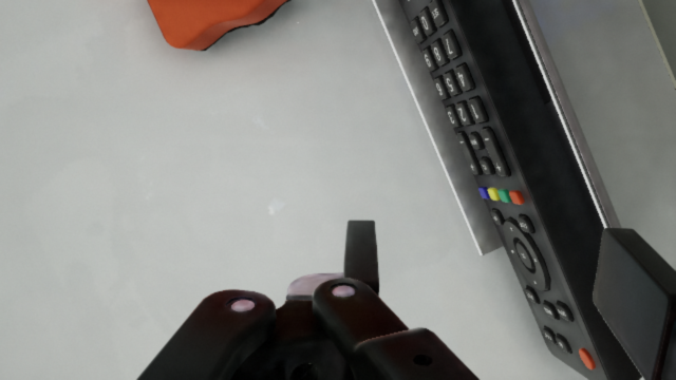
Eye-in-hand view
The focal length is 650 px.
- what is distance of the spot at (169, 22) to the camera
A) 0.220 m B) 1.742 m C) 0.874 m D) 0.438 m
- A
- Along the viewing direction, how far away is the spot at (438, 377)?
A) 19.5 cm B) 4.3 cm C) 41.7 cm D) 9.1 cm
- D
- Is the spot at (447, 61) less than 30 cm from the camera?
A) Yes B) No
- A
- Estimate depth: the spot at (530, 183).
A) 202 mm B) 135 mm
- A
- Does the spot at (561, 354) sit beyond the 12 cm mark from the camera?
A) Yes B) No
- A
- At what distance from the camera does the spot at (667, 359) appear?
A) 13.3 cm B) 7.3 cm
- A
